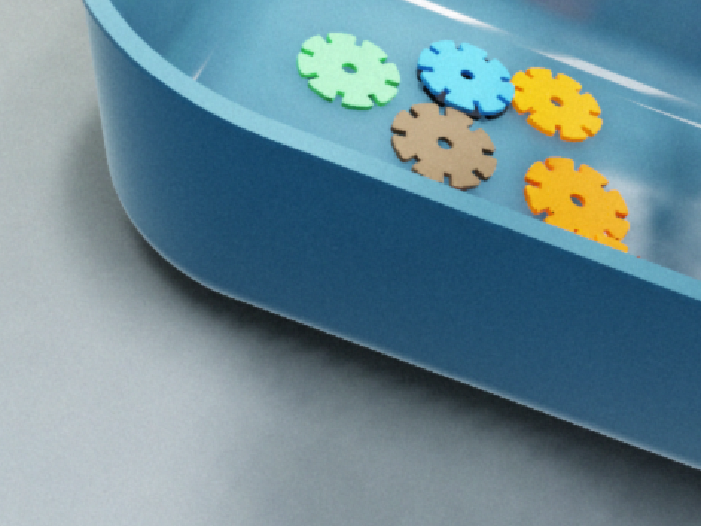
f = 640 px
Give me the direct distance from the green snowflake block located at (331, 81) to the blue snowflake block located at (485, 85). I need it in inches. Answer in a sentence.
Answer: A straight line from the green snowflake block located at (331, 81) to the blue snowflake block located at (485, 85) would be 2.0in long.
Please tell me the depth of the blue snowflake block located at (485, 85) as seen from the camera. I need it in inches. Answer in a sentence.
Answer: In this image, the depth of the blue snowflake block located at (485, 85) is roughly 8.0in.
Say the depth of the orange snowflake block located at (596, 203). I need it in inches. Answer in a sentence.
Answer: The orange snowflake block located at (596, 203) is at a depth of 7.4in.
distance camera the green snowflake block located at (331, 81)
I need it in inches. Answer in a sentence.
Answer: The camera is separated from the green snowflake block located at (331, 81) by 7.3in.
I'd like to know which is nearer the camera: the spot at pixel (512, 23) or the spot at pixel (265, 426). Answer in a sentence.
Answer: Looking at the spot at pixel (512, 23) and the spot at pixel (265, 426), the camera sits closer to the spot at pixel (265, 426).
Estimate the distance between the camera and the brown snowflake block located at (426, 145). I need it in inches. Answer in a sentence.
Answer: In camera coordinates, the brown snowflake block located at (426, 145) has a depth of 7.2in.
